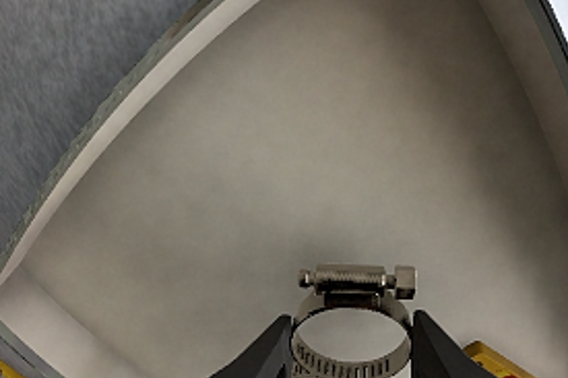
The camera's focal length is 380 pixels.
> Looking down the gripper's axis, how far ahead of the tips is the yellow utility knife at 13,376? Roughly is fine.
1 in
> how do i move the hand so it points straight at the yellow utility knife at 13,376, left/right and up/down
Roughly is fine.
10 in to the left, 5 in down
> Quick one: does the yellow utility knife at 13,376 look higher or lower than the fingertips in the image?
lower
